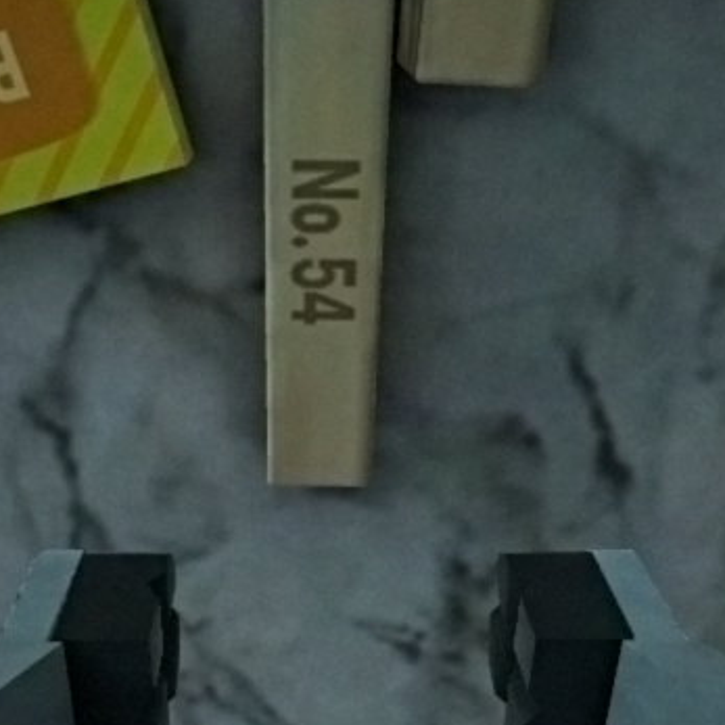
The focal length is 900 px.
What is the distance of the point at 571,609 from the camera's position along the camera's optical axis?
0.297ft

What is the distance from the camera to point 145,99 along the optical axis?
12.6cm

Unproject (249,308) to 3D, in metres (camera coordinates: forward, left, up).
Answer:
(0.149, 0.019, 0.009)

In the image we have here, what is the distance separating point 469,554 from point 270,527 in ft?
0.124

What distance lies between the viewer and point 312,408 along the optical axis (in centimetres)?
12.8

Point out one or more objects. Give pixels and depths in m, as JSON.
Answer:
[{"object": "wooden block", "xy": [306, 293], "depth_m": 0.121}]

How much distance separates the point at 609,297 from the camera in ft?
0.499

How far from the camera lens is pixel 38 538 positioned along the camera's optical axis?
0.163m

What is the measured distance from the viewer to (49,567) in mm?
93

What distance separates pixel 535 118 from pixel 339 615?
0.098m

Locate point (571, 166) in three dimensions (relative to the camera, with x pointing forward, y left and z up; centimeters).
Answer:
(14.3, -3.2, 3.0)

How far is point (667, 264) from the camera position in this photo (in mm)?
151

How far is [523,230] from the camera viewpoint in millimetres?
147

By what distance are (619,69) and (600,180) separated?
16 millimetres

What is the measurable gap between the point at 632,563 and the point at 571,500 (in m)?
0.070
